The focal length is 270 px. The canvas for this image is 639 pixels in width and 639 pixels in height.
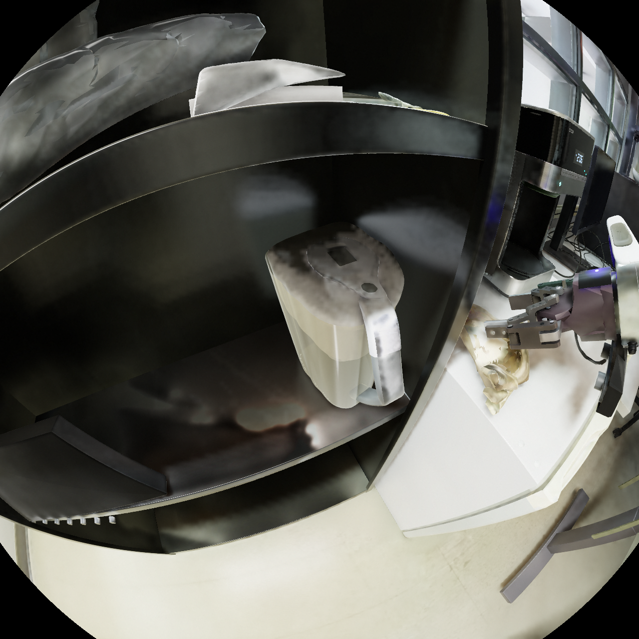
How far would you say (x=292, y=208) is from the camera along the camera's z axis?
1.413ft

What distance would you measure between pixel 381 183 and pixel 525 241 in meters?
0.461

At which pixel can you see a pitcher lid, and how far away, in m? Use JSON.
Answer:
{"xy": [328, 258], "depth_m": 0.311}

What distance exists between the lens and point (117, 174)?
75 mm

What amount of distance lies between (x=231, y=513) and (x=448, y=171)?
3.797 feet

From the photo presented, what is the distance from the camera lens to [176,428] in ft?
1.341

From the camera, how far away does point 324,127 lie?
10.0 centimetres

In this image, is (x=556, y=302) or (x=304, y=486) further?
(x=304, y=486)

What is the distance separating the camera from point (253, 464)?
0.364m

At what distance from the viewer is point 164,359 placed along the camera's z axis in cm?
50.8

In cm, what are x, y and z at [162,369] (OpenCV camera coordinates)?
(-34.1, 10.8, 50.8)

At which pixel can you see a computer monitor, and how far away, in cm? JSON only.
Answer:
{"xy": [593, 204], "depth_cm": 55.7}

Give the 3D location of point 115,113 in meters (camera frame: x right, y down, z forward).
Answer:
(-0.114, -0.115, 0.086)

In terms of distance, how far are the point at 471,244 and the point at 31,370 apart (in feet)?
2.641

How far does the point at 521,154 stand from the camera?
0.291 meters

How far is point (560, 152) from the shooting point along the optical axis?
0.759 ft

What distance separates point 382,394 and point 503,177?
224mm

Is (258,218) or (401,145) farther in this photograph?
(258,218)

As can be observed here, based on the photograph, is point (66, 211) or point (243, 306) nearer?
point (66, 211)
